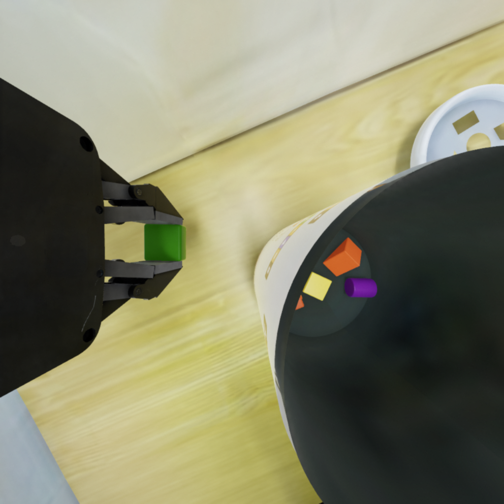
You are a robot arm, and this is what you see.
- How far is it from the fingertips to the purple round block at x=364, y=286? I need it in cm.
= 26.1
- Find: distance between gripper tips and the orange block at x=341, y=256. I need it in cm.
= 22.8
